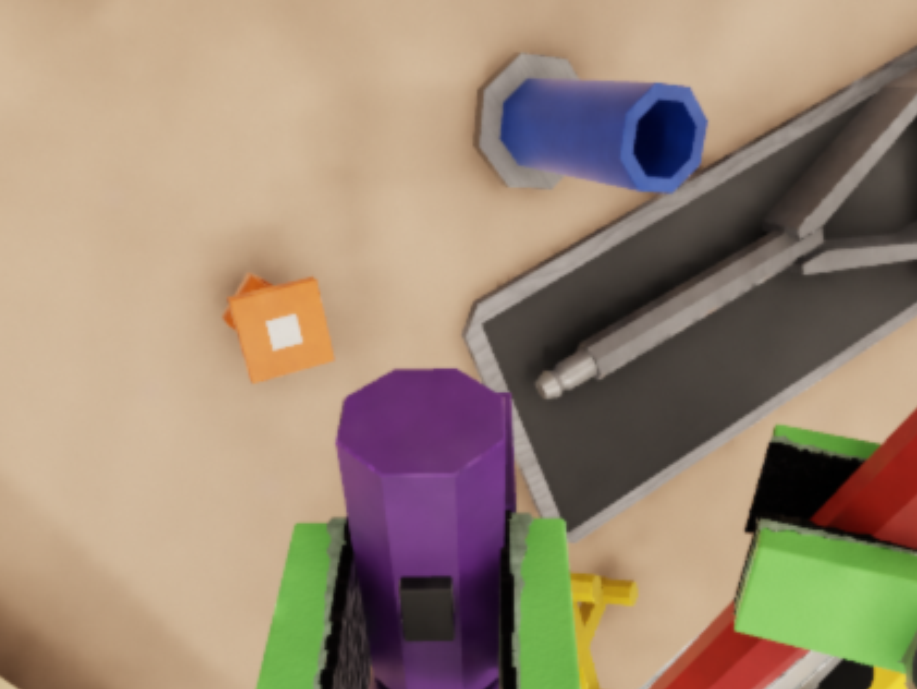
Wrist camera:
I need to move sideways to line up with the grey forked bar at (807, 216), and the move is 14.3 centimetres to the right.
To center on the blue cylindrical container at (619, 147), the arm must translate right.
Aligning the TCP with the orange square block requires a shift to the left.
